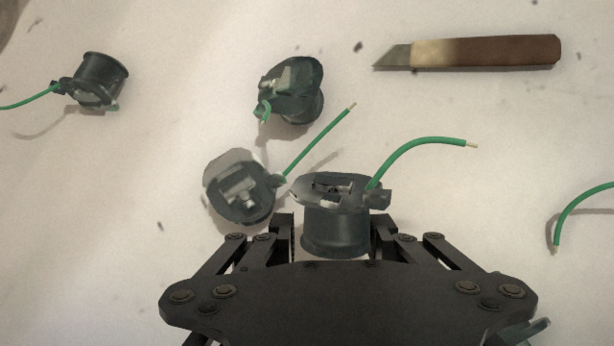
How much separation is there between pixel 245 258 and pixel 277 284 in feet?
0.079

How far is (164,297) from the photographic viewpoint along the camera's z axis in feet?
0.313

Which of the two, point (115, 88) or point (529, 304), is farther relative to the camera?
point (115, 88)

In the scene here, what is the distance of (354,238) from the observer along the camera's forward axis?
15.0 cm

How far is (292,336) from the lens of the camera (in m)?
0.080

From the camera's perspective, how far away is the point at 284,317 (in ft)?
0.284

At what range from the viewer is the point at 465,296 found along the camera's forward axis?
0.306ft

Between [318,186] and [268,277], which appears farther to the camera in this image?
[318,186]

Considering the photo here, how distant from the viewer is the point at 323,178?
0.513 feet

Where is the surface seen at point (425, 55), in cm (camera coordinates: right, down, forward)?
(6.7, -6.7, 22.5)

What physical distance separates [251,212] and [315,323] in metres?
0.121

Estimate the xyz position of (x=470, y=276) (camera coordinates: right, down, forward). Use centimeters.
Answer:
(4.2, 2.7, 10.3)

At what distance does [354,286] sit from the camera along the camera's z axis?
0.098 m

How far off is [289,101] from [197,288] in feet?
0.456

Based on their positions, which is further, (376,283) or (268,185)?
(268,185)

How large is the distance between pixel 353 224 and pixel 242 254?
0.139 ft

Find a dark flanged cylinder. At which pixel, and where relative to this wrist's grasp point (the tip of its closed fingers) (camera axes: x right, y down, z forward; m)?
[350,203], offset (0.006, -0.013, -0.025)

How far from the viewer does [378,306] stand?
0.296ft
